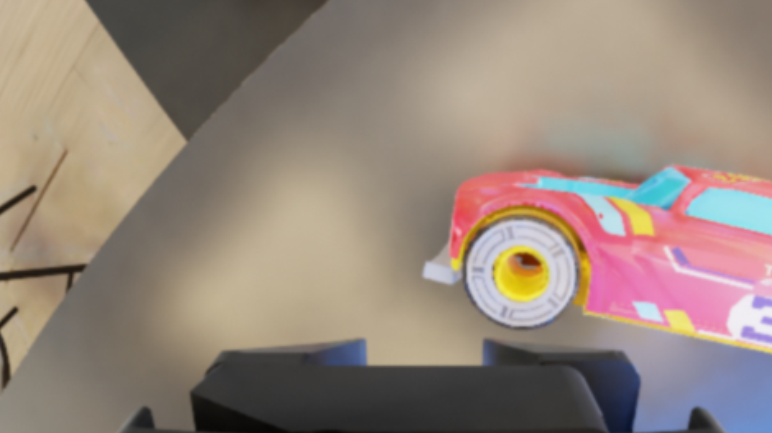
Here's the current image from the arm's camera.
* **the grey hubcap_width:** 1.5 inches
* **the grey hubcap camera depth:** 8.5 inches
